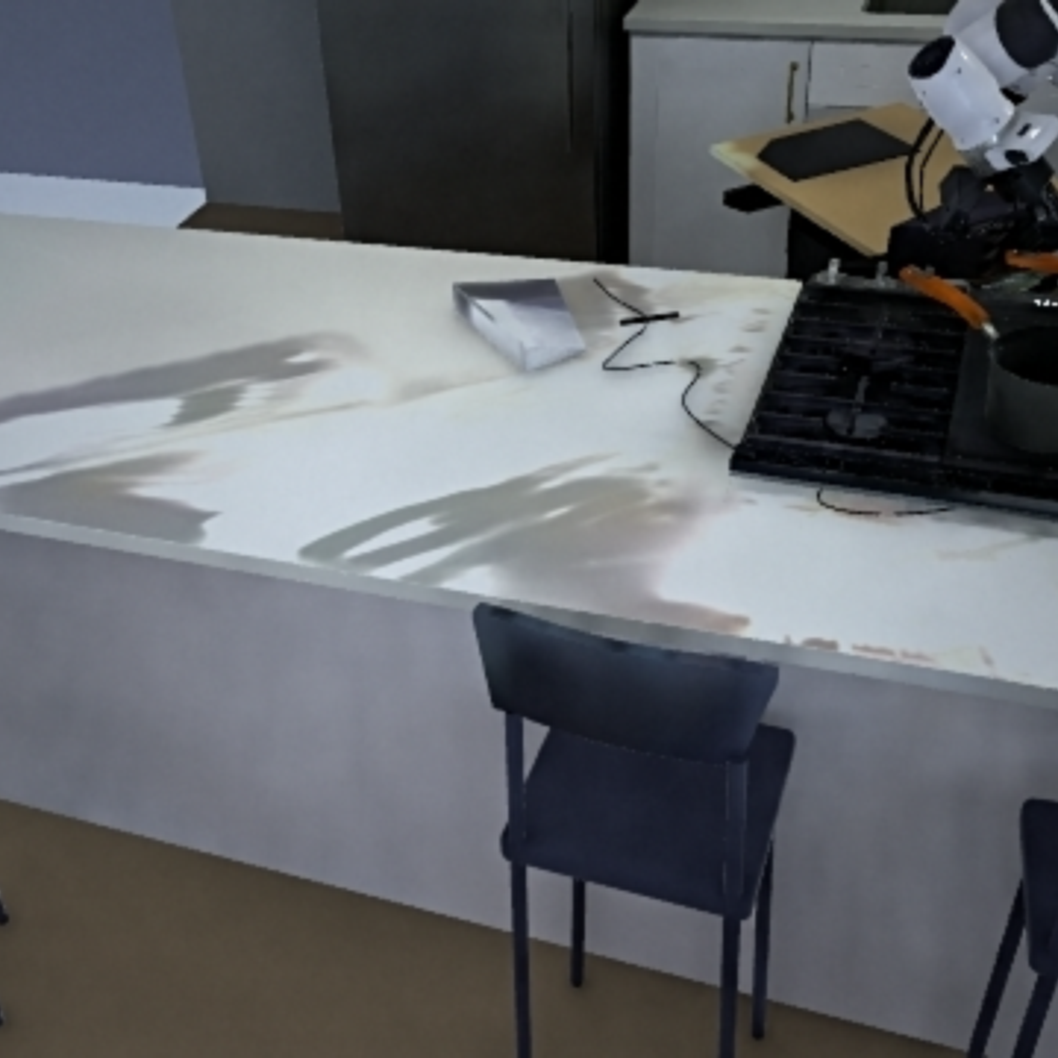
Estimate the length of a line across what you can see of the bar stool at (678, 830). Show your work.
Physical size ≈ 34.0 cm
Endpoints: (503, 830), (775, 830)
Size in pixels = 775 - 503 = 272 px
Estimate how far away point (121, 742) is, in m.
2.588
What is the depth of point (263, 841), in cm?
260.5
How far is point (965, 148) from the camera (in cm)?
187.5
